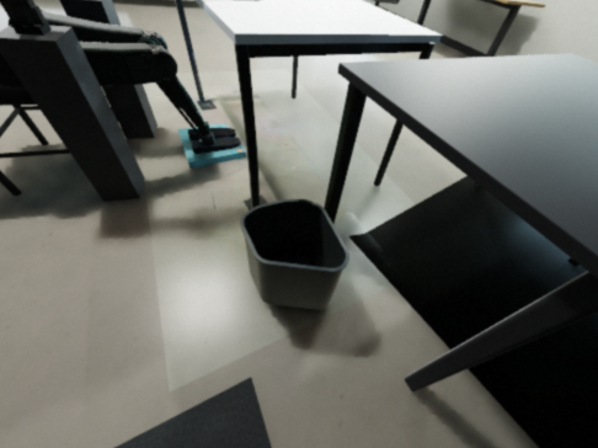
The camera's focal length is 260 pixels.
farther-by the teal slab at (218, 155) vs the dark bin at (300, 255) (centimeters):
35.0
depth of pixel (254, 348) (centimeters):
88.8
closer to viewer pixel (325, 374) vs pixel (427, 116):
pixel (427, 116)
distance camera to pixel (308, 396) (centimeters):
80.6
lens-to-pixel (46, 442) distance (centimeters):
74.5
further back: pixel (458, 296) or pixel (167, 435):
pixel (458, 296)
